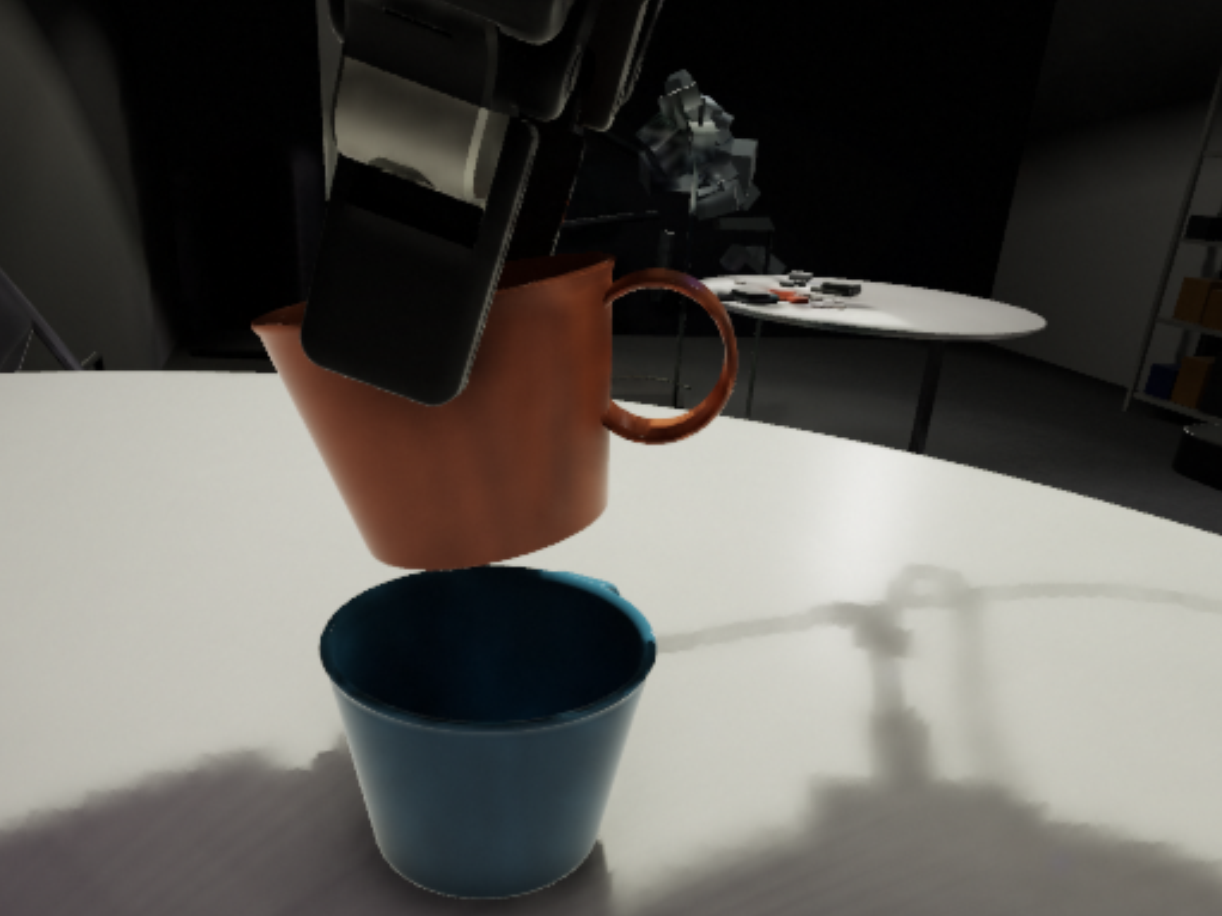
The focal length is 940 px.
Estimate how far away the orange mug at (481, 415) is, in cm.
15.1
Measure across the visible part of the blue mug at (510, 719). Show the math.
Physical size ≈ 5.0 cm
Edge pixels: (356, 768), (645, 678)
Size in the image = √((645 − 356)² + (768 − 678)²) = 303 px
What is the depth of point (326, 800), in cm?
18.5
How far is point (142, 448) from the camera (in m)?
0.371
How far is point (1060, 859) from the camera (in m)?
0.184
